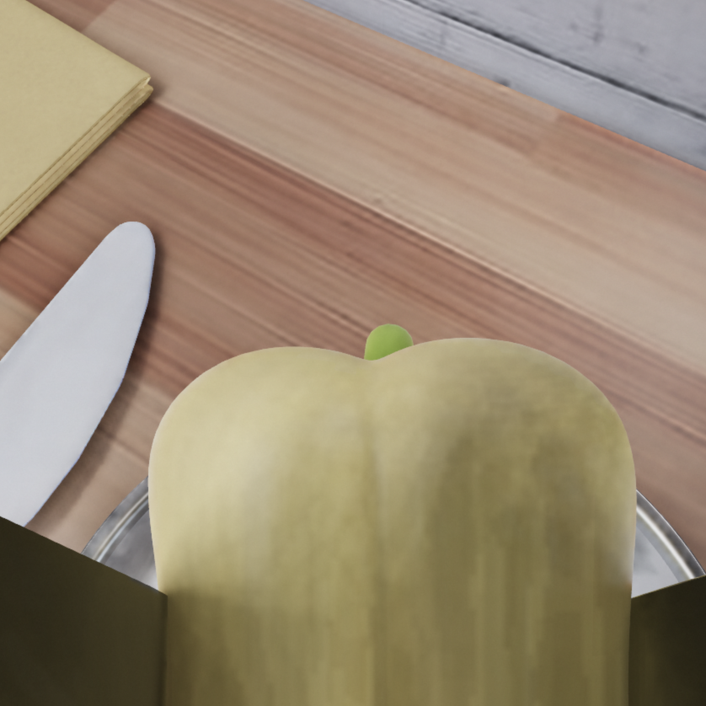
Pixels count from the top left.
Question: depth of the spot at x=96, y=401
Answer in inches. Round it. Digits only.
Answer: 6

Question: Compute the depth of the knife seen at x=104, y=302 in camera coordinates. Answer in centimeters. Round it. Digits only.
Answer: 16

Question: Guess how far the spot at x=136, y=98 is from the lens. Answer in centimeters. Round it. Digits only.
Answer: 19

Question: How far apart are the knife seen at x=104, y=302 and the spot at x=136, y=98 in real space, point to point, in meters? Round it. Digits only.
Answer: 0.06

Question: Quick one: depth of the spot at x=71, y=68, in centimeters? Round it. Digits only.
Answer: 19

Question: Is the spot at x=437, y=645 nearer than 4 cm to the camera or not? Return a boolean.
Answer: False

